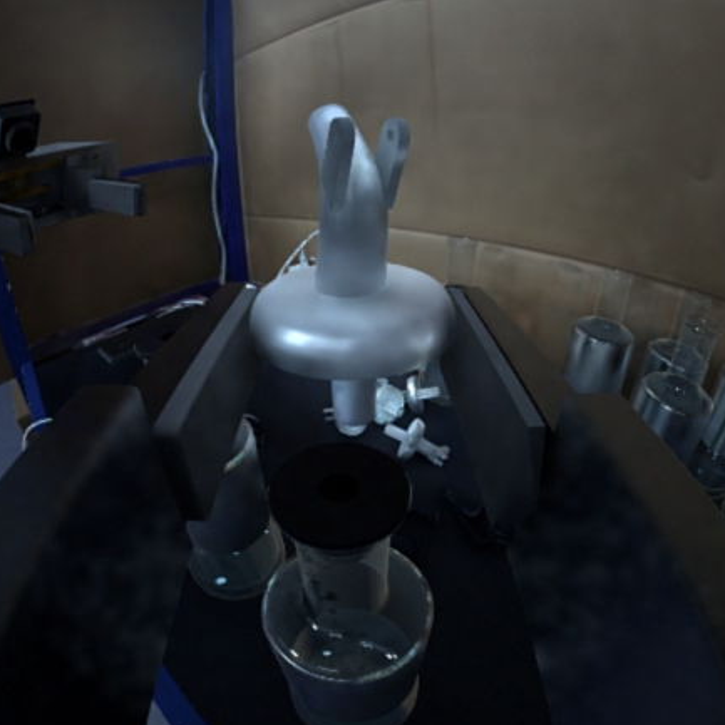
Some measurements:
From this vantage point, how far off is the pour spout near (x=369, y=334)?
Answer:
About 5.6 centimetres.
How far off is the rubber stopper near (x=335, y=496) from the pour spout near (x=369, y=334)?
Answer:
About 5.9 centimetres.
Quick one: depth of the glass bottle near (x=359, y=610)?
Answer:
About 10.1 centimetres.
